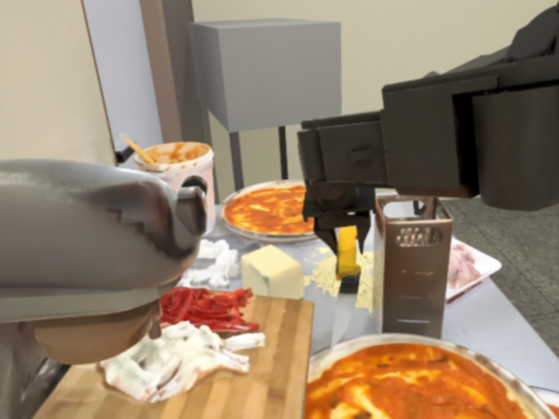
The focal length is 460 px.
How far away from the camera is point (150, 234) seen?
1.189ft

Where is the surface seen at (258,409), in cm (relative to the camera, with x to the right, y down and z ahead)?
(-2.0, 19.9, 46.4)

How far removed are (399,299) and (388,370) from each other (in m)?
0.111

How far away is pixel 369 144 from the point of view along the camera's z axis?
0.456 m

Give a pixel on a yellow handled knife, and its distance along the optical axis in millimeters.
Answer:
(347, 274), 651 millimeters

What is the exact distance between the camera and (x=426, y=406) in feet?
1.832

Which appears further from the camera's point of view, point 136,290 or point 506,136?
point 136,290

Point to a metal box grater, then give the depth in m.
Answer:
(411, 293), 0.680 m

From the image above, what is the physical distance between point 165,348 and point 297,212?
706 millimetres

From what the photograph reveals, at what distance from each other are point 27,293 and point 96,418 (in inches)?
5.97

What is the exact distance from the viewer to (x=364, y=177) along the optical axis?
1.552 ft

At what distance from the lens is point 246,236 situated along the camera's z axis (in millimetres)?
1070

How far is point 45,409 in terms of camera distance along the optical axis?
0.456 meters

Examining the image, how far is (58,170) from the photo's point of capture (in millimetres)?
378

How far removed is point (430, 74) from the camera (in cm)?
116.0

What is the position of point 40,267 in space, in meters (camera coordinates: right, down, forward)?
(-0.179, 0.043, 0.362)

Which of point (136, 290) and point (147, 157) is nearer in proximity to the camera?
point (136, 290)

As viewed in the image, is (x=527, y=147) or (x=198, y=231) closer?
(x=527, y=147)

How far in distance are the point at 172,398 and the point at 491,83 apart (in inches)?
16.13
